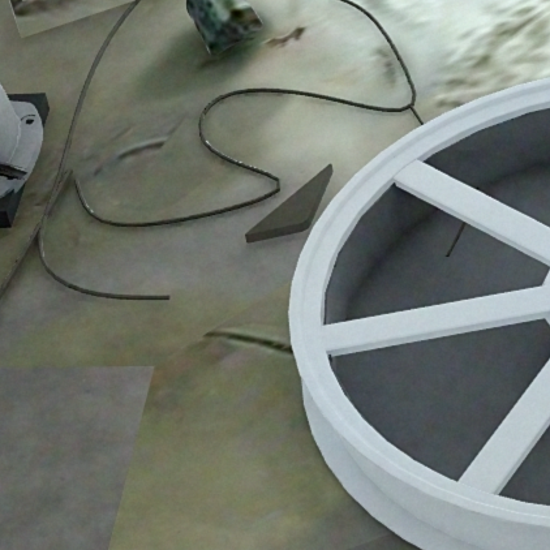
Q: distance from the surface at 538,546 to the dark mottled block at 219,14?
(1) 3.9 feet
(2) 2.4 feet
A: 2
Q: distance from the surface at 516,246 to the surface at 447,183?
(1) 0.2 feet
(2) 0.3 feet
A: 2
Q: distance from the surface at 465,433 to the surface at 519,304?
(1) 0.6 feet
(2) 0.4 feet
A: 2
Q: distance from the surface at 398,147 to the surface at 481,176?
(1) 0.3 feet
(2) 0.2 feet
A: 1
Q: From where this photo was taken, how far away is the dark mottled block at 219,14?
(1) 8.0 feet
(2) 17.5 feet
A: 1
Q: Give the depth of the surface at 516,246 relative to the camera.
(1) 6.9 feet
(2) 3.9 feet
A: 1
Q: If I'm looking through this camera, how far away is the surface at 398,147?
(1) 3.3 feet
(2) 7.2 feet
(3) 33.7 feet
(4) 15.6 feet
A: 2
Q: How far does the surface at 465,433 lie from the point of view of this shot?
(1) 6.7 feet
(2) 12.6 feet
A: 1
